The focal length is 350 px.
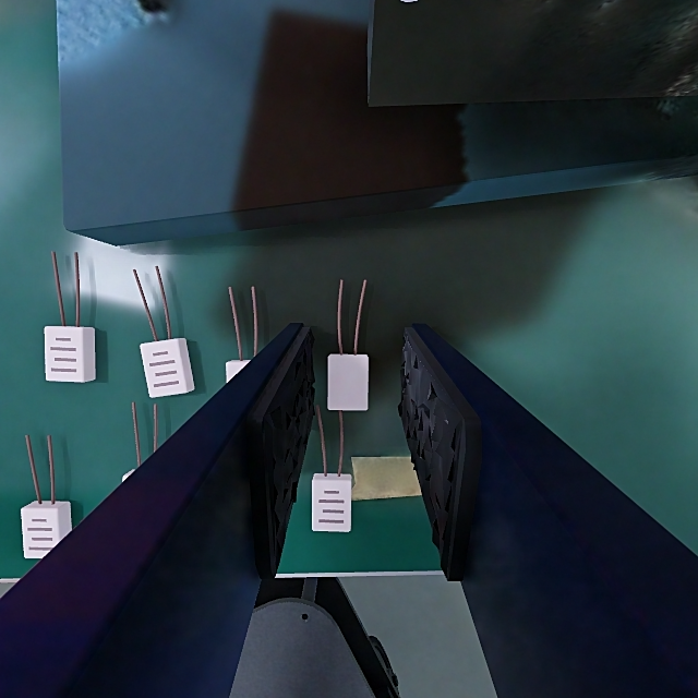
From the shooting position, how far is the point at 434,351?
0.066m

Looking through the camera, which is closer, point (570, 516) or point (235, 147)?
point (570, 516)

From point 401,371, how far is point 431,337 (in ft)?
0.055

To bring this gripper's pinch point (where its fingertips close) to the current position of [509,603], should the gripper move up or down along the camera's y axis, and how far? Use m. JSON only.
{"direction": "down", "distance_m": 0.018}

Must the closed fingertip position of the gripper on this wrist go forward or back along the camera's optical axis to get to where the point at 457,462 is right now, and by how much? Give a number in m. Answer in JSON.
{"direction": "back", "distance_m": 0.049}

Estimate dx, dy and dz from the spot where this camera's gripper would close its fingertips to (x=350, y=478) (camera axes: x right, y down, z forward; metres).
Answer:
(-0.002, 0.029, 0.002)

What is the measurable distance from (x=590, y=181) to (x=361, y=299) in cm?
6.3

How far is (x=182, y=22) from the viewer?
0.075 metres

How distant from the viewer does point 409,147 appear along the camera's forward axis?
7.6 cm

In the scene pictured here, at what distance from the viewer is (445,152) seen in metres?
0.076

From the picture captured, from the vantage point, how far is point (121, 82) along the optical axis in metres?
0.076

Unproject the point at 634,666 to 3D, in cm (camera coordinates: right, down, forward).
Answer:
(1.5, 1.7, 1.9)

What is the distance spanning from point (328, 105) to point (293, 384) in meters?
0.061

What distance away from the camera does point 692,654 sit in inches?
0.66

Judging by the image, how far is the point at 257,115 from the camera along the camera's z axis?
0.076m

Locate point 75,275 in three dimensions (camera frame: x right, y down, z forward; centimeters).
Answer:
(-7.2, -1.9, 9.2)

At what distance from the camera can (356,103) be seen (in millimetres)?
75

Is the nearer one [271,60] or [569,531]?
[569,531]

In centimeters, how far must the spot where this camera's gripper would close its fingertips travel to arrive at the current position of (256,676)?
61.6

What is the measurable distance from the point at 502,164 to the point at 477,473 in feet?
0.221

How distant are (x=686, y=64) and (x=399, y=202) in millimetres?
55

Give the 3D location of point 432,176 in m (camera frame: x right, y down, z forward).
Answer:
(0.018, -0.038, 0.076)

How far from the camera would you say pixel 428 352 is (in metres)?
0.067

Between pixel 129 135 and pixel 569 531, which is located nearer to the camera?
pixel 569 531
